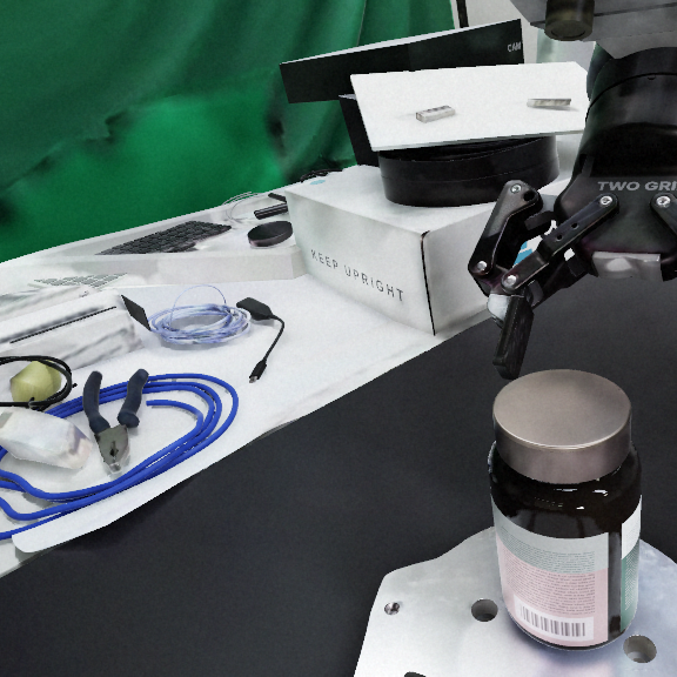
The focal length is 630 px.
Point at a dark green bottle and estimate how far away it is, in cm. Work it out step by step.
Position in the image: (555, 563)
Endpoints: (497, 545), (639, 546)
Apparent span = sqrt((639 - 497)**2 + (546 - 545)**2) = 142 px
Actual span ~ 6.0 cm
Distance = focal length * actual span / apparent span = 630 * 6.0 / 142 = 26.6 cm
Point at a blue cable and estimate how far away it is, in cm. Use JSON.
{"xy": [174, 458], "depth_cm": 53.4}
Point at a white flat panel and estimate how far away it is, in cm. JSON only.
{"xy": [550, 108], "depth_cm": 69.7}
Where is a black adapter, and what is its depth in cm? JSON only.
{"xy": [262, 310], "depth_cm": 77.5}
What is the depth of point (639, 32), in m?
0.294
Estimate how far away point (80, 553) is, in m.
0.429
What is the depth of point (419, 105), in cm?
70.5
